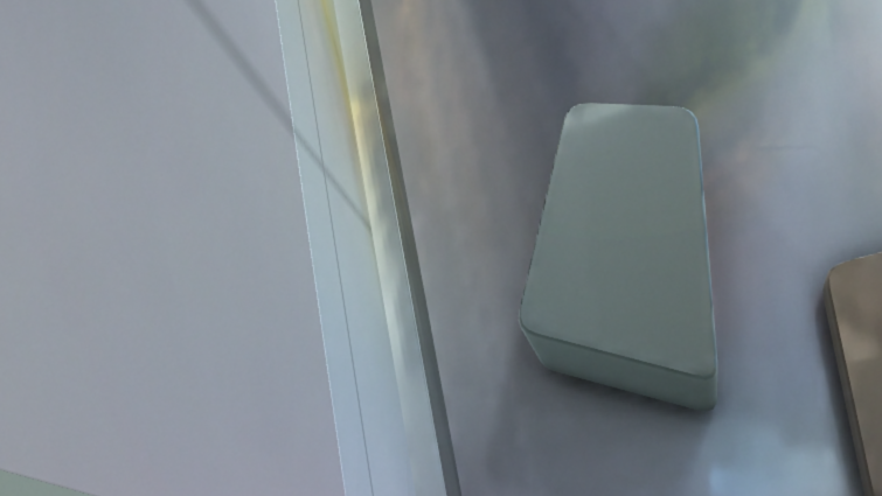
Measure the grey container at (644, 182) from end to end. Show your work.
Real size ≈ 13.2 cm
Endpoints: (617, 104), (617, 388)
Apparent size = 388 - 104 = 284 px
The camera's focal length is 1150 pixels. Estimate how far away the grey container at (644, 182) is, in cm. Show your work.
Distance = focal length · real size / apparent size = 1150 · 13.2 / 284 = 53.5 cm
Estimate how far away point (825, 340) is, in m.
0.540
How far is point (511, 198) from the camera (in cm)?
60.3
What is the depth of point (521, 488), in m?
0.547
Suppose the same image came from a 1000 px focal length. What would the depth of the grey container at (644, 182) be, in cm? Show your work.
Distance = focal length · real size / apparent size = 1000 · 13.2 / 284 = 46.5 cm
